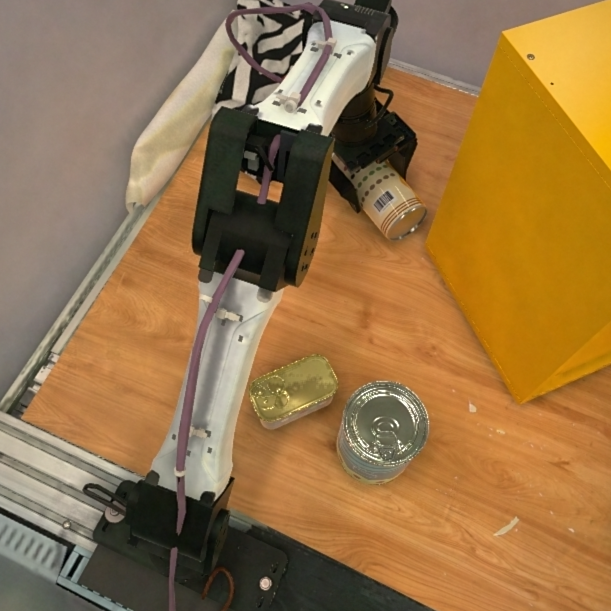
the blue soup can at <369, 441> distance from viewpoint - 62 cm
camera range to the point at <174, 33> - 85 cm
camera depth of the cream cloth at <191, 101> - 89 cm
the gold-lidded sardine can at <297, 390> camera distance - 70 cm
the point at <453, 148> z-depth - 92 cm
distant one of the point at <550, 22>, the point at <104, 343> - the point at <104, 343>
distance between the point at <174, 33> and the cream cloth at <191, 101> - 9 cm
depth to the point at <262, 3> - 93 cm
